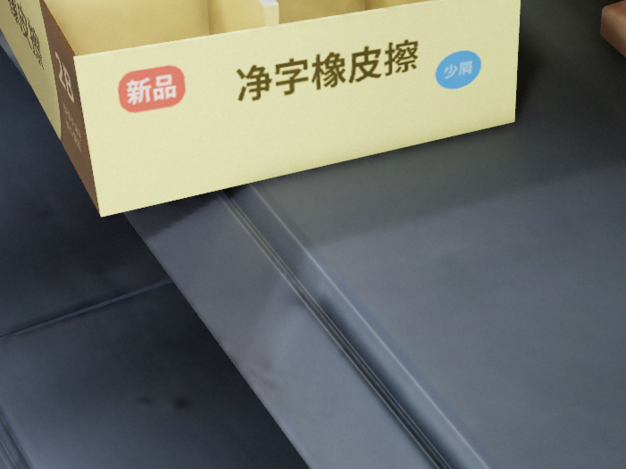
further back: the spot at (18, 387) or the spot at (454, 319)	The spot at (18, 387).
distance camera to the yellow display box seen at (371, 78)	65.0 cm.
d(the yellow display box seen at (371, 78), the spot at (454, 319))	9.3 cm.
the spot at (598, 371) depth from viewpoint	59.1 cm.
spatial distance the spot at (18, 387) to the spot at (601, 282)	55.0 cm.
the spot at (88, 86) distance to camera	60.8 cm.
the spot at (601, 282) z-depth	62.2 cm.
